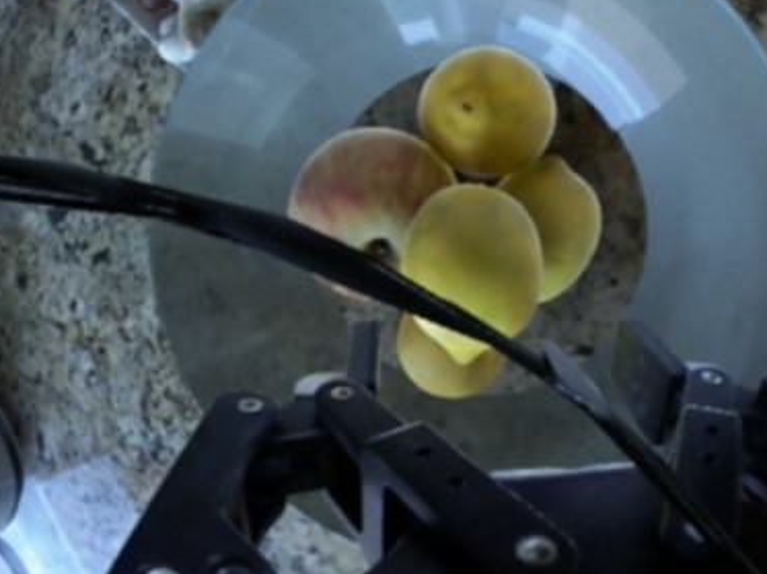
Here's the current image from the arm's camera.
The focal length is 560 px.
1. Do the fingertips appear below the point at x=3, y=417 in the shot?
No.
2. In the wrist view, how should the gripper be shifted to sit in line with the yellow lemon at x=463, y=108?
Shift 0.1 inches to the left and 2.5 inches up.
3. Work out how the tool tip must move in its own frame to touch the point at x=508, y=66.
The fingertips will meet the point at x=508, y=66 after a gripper-frame move of 0.7 inches to the right, 3.2 inches up and 3.2 inches forward.
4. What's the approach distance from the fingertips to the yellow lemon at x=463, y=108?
Roughly 3.0 inches ahead of the tips.
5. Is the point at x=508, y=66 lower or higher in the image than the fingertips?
In the image, the point at x=508, y=66 appears higher than the fingertips.
